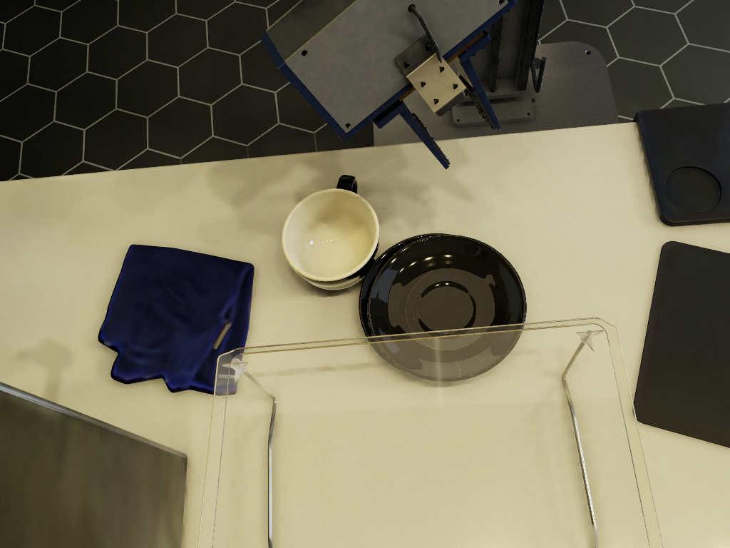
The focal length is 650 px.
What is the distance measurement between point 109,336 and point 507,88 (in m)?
0.979

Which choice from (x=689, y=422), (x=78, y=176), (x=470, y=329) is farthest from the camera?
(x=78, y=176)

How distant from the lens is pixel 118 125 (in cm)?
198.1

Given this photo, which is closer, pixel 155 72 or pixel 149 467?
pixel 149 467

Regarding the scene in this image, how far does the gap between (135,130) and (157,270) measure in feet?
4.567

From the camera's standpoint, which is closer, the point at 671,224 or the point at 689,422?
the point at 689,422

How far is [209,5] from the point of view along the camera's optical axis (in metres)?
2.139

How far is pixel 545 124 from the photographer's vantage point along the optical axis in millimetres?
1367

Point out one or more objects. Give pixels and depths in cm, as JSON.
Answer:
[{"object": "blue cloth", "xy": [176, 309], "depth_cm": 70.6}, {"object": "cup", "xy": [322, 247], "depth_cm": 71.8}]

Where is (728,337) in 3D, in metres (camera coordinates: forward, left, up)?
(0.633, -0.357, -0.063)

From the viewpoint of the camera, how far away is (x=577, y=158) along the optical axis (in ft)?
2.414

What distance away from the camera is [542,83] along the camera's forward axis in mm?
1409

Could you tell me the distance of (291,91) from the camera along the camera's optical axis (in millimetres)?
1955

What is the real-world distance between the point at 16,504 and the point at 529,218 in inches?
21.53

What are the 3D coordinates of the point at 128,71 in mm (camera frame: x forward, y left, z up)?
(2064, 756, 647)

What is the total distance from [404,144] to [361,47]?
13.87 inches

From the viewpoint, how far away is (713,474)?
58.9cm

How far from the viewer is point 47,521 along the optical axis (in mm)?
408
